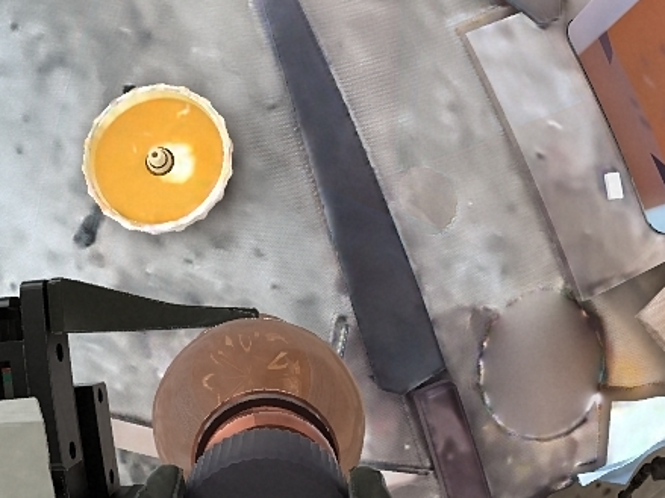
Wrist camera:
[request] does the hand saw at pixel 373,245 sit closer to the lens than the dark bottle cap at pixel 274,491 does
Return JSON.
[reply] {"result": false}
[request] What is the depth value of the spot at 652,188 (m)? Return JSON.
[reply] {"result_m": 0.38}
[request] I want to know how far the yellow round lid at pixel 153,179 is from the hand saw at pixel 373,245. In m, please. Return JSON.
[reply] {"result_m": 0.15}
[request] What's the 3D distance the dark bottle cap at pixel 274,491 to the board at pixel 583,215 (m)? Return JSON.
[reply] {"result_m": 0.37}
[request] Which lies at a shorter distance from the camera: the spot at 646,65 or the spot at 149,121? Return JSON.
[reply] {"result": "spot at 646,65"}
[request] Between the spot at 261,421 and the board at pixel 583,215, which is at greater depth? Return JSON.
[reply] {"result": "board at pixel 583,215"}
